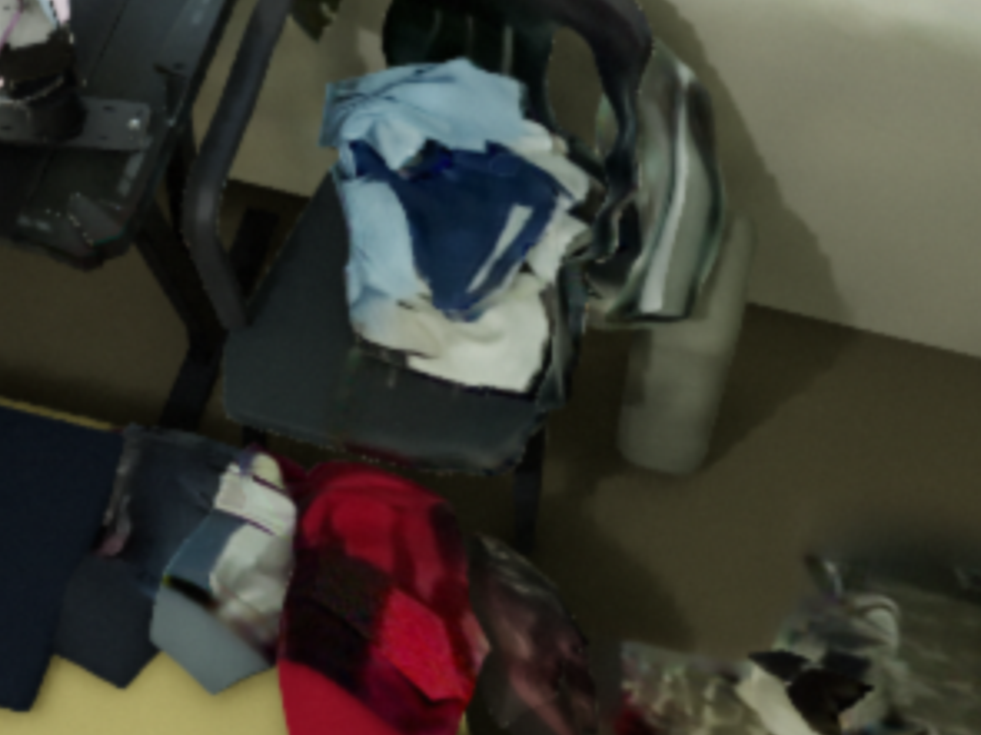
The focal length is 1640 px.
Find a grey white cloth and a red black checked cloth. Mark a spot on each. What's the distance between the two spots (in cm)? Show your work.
Grey white cloth: at (204, 593), depth ≈ 191.2 cm
Red black checked cloth: at (380, 563), depth ≈ 193.1 cm
Difference in the image plane ≈ 20.6 cm
Depth difference = 193.1 − 191.2 = 1.9 cm
Distance = √(difference in the image plane² + depth difference²) = √(20.6² + 1.9²) = 20.7 cm
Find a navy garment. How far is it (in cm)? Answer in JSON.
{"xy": [453, 194], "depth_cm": 214.7}
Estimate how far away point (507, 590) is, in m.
2.040
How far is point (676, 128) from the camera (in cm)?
214.1
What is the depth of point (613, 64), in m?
2.064
